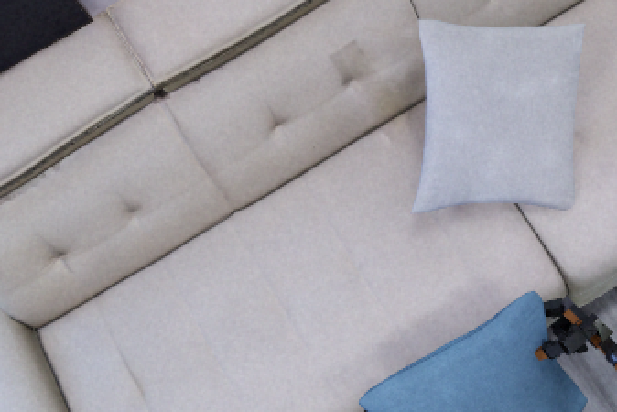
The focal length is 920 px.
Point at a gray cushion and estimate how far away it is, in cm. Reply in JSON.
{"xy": [498, 123], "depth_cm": 205.5}
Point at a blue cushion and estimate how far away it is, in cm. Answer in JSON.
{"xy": [453, 409], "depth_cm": 193.3}
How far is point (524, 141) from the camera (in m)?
2.09
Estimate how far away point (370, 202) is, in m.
2.29
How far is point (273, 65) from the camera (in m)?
2.12
